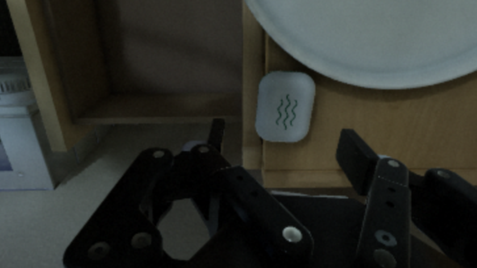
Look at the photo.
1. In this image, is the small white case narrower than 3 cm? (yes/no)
No
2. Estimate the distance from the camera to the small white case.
20.6 cm
